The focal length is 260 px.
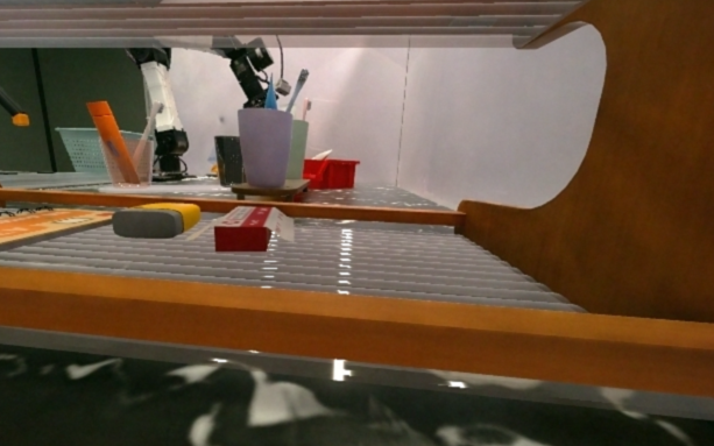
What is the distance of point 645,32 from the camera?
0.350 ft

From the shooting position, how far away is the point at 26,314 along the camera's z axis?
0.06 metres

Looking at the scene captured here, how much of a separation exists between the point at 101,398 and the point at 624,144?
0.621 ft

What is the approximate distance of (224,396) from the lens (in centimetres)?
6.8

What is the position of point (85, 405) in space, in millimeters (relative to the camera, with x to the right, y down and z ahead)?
(-72, 48, 58)

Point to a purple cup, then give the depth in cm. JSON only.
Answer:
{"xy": [264, 164], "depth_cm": 34.1}

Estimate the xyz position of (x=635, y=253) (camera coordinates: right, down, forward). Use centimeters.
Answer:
(9.3, 1.0, 10.7)

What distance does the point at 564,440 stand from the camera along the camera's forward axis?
0.07m

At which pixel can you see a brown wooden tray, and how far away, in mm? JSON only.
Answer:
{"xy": [240, 190], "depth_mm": 337}

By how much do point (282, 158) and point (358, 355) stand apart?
336 mm

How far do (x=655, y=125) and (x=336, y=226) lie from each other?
0.720 feet

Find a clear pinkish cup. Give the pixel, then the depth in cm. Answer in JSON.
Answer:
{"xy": [133, 153], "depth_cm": 41.2}

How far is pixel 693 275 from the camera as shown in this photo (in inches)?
3.61

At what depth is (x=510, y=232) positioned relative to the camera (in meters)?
0.17

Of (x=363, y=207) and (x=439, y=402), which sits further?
(x=363, y=207)

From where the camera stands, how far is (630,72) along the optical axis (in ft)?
0.36

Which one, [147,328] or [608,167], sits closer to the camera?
[147,328]

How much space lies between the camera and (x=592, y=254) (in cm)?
12.3

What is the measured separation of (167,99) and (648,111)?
973 mm

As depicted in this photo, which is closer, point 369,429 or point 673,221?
point 369,429
